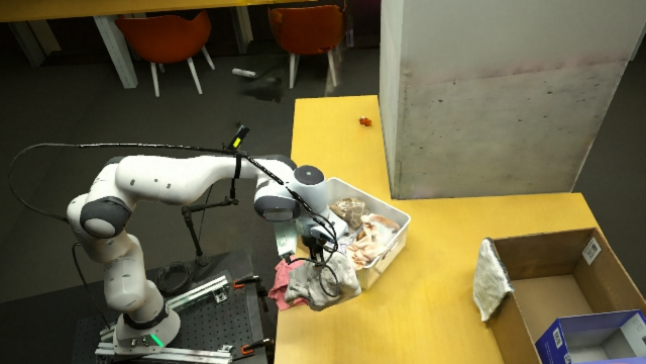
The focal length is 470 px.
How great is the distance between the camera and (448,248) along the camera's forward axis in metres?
1.823

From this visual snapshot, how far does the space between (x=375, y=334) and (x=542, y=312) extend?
57.6cm

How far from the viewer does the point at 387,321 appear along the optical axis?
1.619 metres

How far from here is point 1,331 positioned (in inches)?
66.83

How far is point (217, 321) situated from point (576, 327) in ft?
3.765

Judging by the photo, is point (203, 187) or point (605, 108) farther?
point (605, 108)

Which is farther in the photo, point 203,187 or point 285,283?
point 285,283

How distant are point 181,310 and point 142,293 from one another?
41.2cm

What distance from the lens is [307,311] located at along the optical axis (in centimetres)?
166.3

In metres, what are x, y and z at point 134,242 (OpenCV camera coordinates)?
(-0.548, 0.175, 1.357)

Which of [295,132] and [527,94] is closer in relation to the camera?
[527,94]

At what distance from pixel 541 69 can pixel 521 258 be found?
0.642 metres

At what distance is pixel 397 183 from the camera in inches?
76.98

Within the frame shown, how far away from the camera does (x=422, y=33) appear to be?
1.479 metres

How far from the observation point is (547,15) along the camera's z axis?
143.8 centimetres

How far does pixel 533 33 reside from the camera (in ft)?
4.854

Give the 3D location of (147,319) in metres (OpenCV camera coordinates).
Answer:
(-0.546, 0.426, 1.454)
